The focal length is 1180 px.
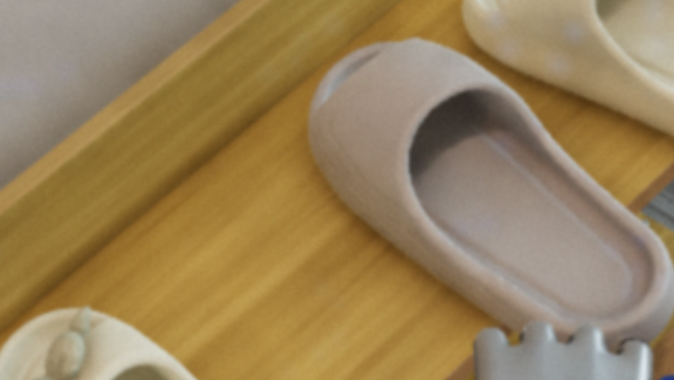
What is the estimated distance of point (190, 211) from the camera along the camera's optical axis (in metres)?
0.741

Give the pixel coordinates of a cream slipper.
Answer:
(639,17)

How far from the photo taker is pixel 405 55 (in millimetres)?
697

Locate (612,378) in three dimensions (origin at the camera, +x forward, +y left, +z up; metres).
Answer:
(0.475, -0.110, -0.075)

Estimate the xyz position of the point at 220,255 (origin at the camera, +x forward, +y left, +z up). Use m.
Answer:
(0.713, 0.071, -0.040)

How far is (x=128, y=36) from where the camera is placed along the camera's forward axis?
0.751 metres

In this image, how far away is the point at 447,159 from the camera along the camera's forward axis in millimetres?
697

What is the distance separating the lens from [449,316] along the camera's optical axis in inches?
25.62

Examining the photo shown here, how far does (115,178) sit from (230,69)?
9.9 cm

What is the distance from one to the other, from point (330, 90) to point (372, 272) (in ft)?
0.422

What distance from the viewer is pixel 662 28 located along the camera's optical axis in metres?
0.715

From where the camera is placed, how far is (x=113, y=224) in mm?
736

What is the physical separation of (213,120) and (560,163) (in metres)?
0.224

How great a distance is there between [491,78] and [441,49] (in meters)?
0.049

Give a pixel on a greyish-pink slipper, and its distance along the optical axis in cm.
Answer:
[418, 101], 65.2 cm

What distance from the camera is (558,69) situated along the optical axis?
0.719m

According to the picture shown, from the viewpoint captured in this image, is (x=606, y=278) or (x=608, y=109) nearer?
(x=606, y=278)

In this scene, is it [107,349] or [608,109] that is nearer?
[107,349]

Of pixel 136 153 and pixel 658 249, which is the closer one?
pixel 658 249
